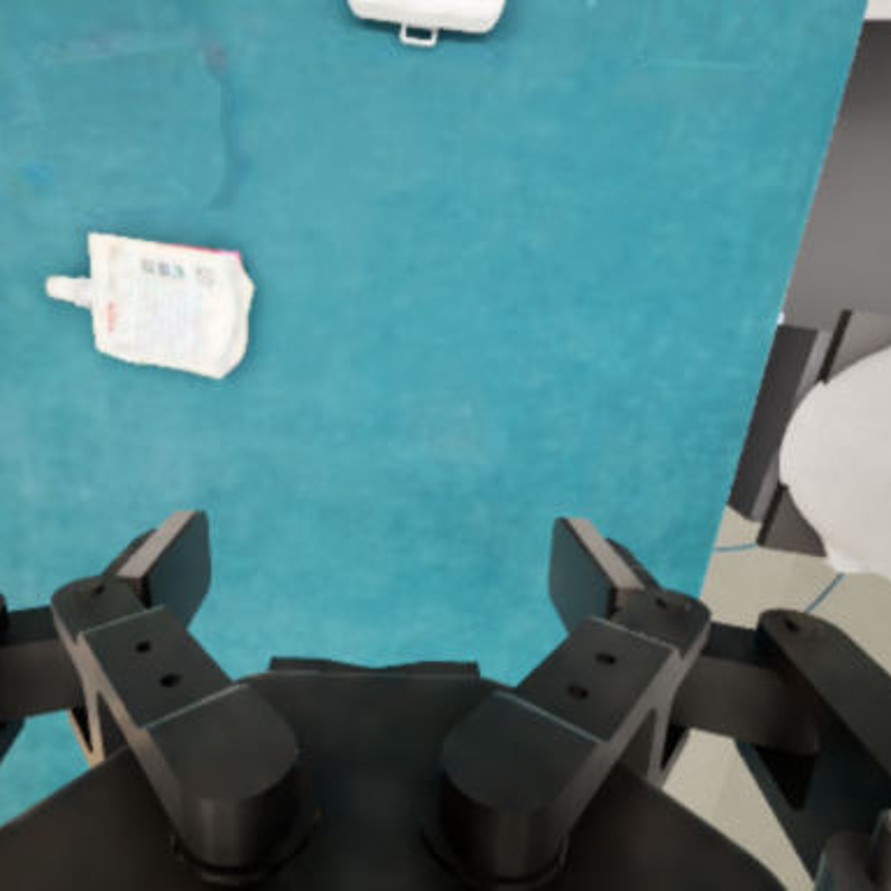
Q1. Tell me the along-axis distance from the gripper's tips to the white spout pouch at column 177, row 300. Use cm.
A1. 25.2 cm more.

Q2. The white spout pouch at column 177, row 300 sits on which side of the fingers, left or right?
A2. Hmm, left.

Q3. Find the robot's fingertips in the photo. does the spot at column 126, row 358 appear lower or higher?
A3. The spot at column 126, row 358 is higher in the photo.

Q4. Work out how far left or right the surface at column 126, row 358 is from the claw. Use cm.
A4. 17.9 cm to the left.

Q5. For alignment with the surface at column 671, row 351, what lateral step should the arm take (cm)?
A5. Maybe 19.4 cm to the right.

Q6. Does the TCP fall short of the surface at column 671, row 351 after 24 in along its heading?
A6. nope

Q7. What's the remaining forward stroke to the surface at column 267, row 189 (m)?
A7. 0.276 m.

